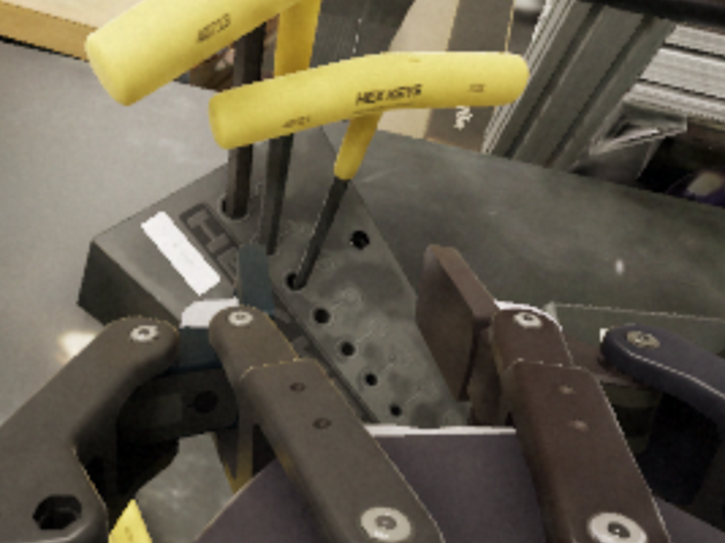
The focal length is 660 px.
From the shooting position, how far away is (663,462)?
13.8cm

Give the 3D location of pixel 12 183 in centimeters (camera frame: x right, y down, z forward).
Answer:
(-19.5, -4.8, 32.8)

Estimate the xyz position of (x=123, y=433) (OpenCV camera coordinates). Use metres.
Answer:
(-0.046, 0.030, 0.116)

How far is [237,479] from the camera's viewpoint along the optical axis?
0.365 feet

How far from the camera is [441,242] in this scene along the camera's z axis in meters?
0.37

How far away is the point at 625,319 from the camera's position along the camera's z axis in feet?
1.00

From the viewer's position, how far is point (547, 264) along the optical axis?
0.37 m

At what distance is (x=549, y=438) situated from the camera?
95 mm

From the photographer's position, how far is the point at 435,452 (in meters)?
0.10

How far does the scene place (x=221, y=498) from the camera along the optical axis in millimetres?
270

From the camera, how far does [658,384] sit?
12.7 centimetres
